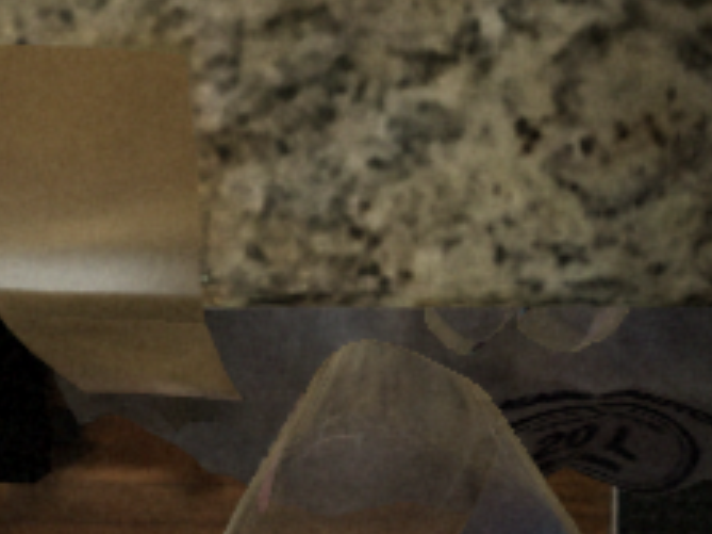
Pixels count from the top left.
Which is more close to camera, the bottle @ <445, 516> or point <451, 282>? the bottle @ <445, 516>
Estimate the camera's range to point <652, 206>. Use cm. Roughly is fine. 18 cm
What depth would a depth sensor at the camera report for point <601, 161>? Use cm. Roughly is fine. 18 cm
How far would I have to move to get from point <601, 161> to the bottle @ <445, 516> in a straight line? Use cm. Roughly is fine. 10 cm
